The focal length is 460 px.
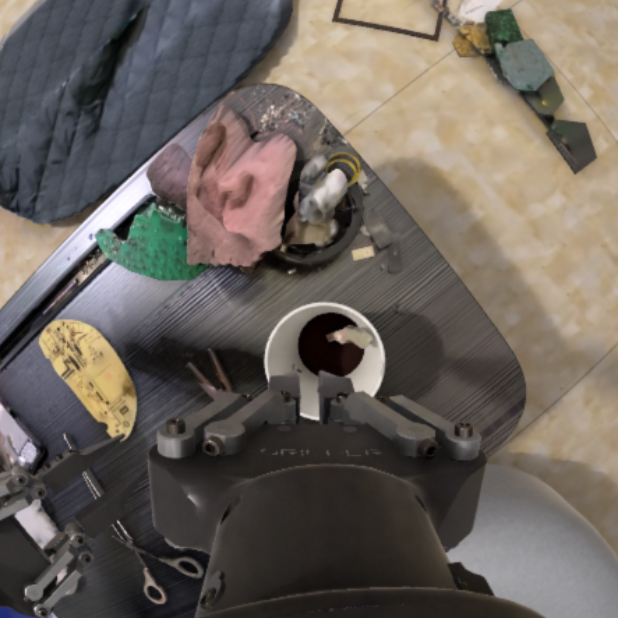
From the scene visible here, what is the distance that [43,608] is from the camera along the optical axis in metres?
0.200

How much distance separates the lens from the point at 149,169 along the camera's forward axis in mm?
385

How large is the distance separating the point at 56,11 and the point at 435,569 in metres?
0.878

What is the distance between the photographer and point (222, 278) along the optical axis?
0.390 metres

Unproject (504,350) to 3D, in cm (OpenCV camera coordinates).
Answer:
(16.5, 3.7, 36.9)

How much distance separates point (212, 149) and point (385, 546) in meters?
0.354

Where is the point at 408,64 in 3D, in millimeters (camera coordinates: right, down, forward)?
(152, -354, 607)

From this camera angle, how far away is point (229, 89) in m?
0.606

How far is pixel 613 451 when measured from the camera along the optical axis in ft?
2.010

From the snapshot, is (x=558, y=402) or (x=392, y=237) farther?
(x=558, y=402)

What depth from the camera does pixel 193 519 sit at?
0.103 meters

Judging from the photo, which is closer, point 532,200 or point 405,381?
point 405,381

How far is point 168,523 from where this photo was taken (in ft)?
0.364

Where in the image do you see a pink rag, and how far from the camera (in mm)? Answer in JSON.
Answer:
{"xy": [243, 218], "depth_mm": 346}

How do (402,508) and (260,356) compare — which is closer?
(402,508)

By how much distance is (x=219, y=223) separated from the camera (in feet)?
1.183

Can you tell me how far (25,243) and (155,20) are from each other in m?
0.436

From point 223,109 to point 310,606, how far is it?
0.386 metres

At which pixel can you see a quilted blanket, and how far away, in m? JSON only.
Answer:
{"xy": [73, 122], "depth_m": 0.623}
